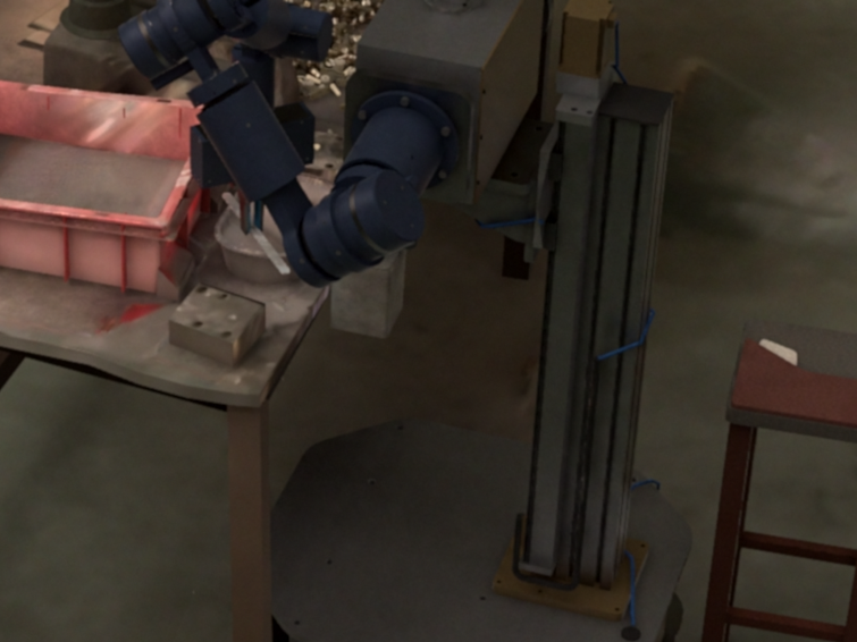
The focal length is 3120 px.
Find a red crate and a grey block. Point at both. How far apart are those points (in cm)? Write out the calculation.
Red crate: pixel (7, 193), depth ≈ 429.3 cm
Grey block: pixel (201, 328), depth ≈ 404.9 cm
Offset in the image plane ≈ 33.7 cm
Depth offset = 429.3 − 404.9 = 24.4 cm
Total distance = √(offset in the image plane² + depth offset²) = √(33.7² + 24.4²) = 41.6 cm
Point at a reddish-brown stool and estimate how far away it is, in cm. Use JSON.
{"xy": [826, 397], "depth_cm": 440.7}
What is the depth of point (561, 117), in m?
3.926
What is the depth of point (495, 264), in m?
5.749
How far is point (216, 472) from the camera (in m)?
5.252
